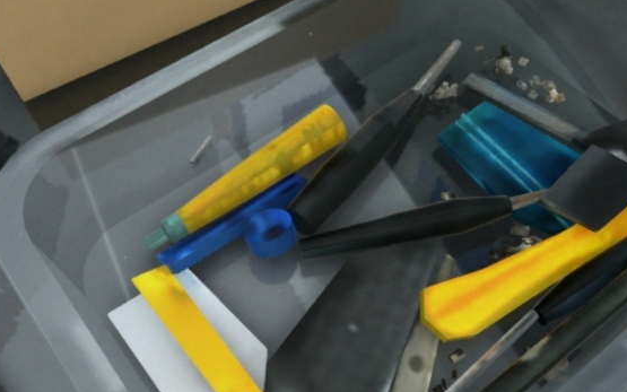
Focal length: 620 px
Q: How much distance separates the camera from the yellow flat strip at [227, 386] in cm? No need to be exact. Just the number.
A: 14
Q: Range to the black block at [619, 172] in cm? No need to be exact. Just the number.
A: 17
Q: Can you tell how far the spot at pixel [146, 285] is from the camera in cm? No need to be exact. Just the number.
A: 16
